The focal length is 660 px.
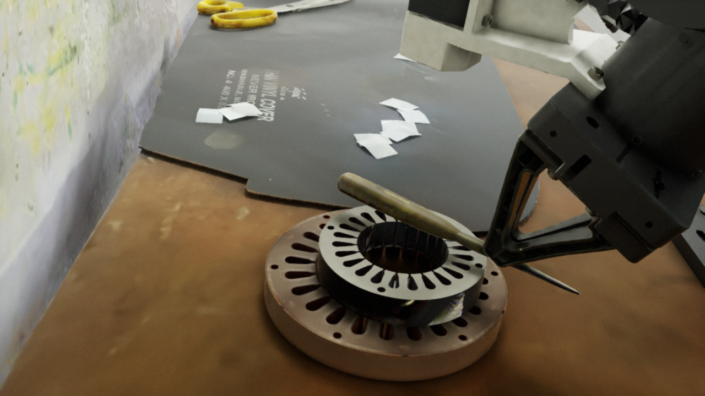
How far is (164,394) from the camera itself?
11.29 inches

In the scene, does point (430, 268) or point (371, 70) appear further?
point (371, 70)

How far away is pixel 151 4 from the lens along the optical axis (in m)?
0.711

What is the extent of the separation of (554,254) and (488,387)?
0.231 ft

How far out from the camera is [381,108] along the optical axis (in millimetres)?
587

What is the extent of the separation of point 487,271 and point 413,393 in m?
0.090

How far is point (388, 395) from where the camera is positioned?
299 millimetres

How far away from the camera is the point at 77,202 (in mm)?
549

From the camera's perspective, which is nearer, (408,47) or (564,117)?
(564,117)

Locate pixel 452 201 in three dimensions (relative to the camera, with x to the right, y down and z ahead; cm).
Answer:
(6.9, 0.2, 45.3)

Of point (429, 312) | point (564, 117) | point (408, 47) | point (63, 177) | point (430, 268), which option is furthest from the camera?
point (63, 177)

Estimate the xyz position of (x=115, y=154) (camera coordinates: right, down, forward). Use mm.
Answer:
(-229, -42, 637)

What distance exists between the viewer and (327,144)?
0.511 metres

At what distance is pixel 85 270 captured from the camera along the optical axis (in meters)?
0.355

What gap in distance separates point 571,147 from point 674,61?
4.4cm

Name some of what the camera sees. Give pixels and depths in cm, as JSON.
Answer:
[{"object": "yellow handled scissors", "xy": [256, 16], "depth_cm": 79.0}, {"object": "slotted metal ring plate", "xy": [370, 226], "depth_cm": 35.9}]

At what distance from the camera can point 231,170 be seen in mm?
459

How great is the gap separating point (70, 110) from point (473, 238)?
1.147ft
